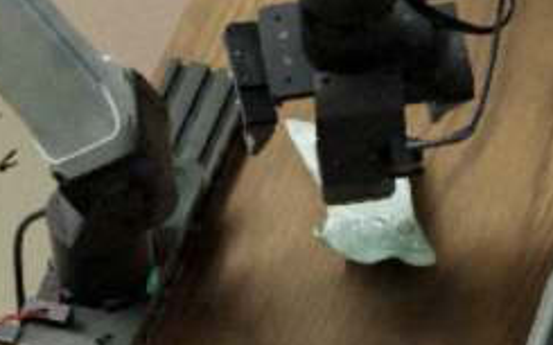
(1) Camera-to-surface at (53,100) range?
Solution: 7.7 ft from the camera.
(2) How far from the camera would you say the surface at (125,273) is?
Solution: About 8.1 ft.
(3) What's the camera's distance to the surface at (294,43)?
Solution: Maybe 7.9 ft.
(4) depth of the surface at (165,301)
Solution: About 8.3 ft.
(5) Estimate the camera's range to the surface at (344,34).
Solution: I'd estimate 7.7 ft.
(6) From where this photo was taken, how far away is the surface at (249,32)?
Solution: I'd estimate 7.9 ft.
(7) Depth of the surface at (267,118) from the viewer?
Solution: Close to 7.9 ft.
